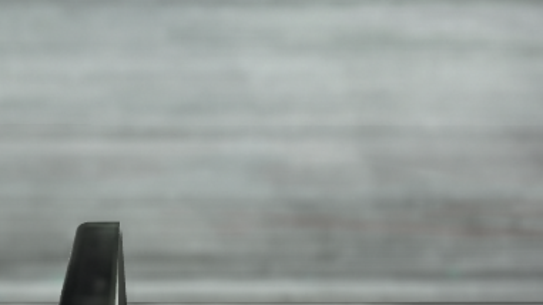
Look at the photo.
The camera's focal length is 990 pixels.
Depth reading at the surface at (520, 101) in centimeters? 29.4 cm
Depth reading at the surface at (498, 14) in centimeters? 29.0 cm
Depth reading at the surface at (456, 36) in centimeters? 29.0 cm
Depth reading at the surface at (100, 27) in centimeters? 28.0 cm
Depth reading at the surface at (518, 17) in centimeters? 29.1 cm
Depth reading at the surface at (54, 46) in centimeters? 28.0 cm
What's the depth to the surface at (157, 59) in centimeters? 28.3 cm
